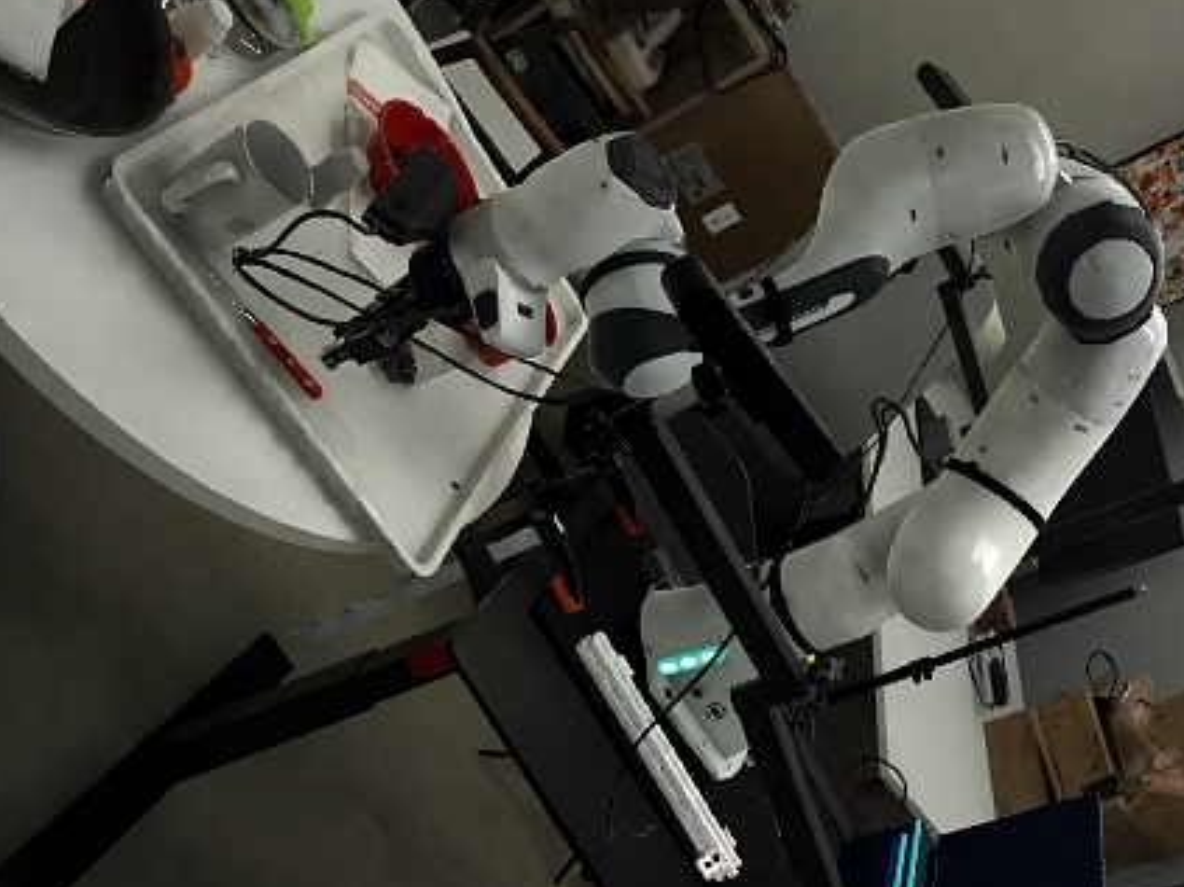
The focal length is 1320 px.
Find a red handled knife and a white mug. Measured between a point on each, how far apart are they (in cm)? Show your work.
Red handled knife: pixel (264, 337), depth ≈ 119.6 cm
White mug: pixel (264, 158), depth ≈ 118.9 cm
Gap across the image ≈ 16.0 cm
Depth gap = 119.6 - 118.9 = 0.7 cm
Straight-line distance = sqrt(gap across the image^2 + depth gap^2) = sqrt(16.0^2 + 0.7^2) = 16.0 cm
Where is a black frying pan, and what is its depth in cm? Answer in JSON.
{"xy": [85, 76], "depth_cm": 111.9}
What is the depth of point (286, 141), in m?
1.176
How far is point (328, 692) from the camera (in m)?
1.603
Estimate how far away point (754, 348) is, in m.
0.713
